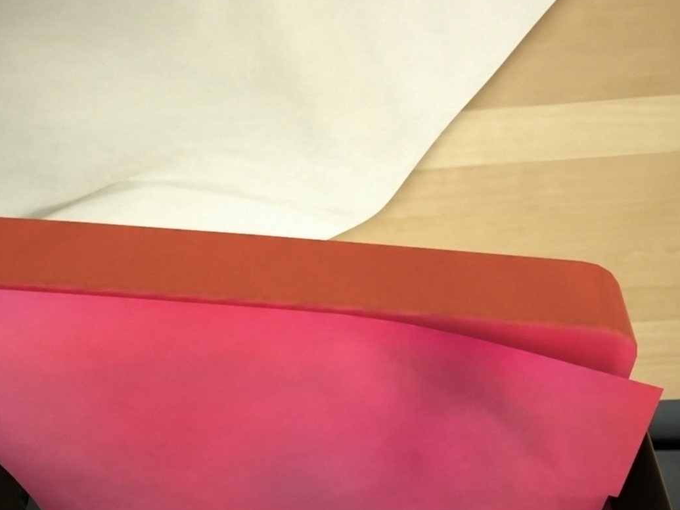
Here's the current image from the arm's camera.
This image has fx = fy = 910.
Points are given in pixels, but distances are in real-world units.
Work out how far the spot at pixel x=550, y=85 is from the spot at pixel x=420, y=487. A rough figure will do. Don't use digits. -> Twenty-two centimetres
How far is the spot at pixel x=264, y=470 from me, looking through this camera? A rough figure will do. Don't use digits. -> Ten centimetres
Who is nearer to the camera, the spot at pixel x=161, y=2 or the spot at pixel x=360, y=404? -> The spot at pixel x=360, y=404
camera to the spot at pixel x=123, y=69 distance pls
A rough figure will do. Don't use digits. -> Twenty-one centimetres
From the camera, how far is the spot at pixel x=167, y=502? A rough figure will do. Don't use digits. -> Ten centimetres
